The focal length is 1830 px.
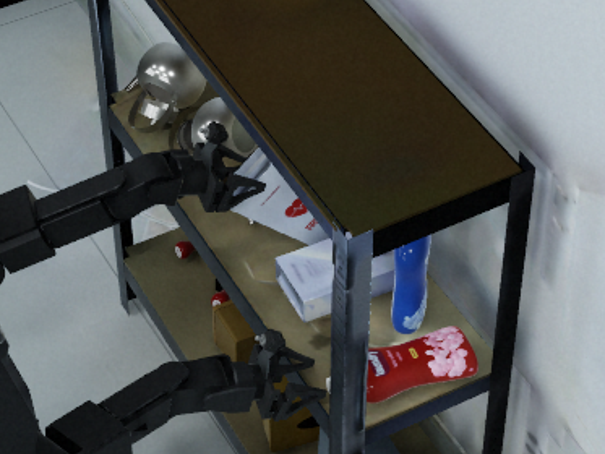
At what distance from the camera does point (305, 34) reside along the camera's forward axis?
9.190 feet

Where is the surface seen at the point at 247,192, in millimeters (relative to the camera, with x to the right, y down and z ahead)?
(-88, -56, 2917)

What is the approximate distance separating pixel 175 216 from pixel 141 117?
0.760ft

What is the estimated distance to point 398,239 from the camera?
100.47 inches

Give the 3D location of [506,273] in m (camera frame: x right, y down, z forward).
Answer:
(0.304, 0.069, 2.726)

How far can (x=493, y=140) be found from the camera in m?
2.635

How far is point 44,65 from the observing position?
428.5 centimetres

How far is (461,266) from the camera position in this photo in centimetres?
304.4

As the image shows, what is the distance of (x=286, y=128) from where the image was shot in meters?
2.654

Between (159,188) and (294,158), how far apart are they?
30.8 centimetres

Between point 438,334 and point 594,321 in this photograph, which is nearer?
point 594,321

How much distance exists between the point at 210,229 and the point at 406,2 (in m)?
0.542

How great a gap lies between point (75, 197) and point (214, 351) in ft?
2.336

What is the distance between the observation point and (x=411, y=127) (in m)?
2.655

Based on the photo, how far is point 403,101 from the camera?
269.4 centimetres

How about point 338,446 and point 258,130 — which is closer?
point 258,130
